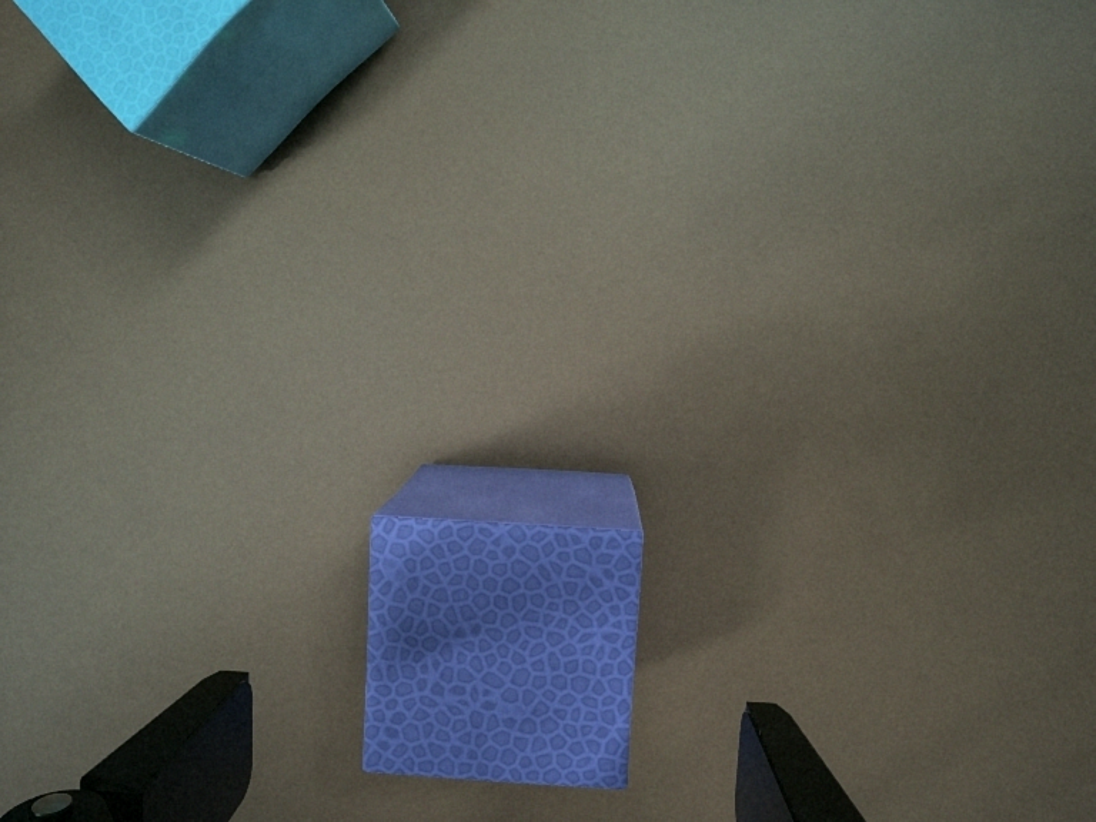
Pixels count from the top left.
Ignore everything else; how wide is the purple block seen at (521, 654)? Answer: approx. 5.9 cm
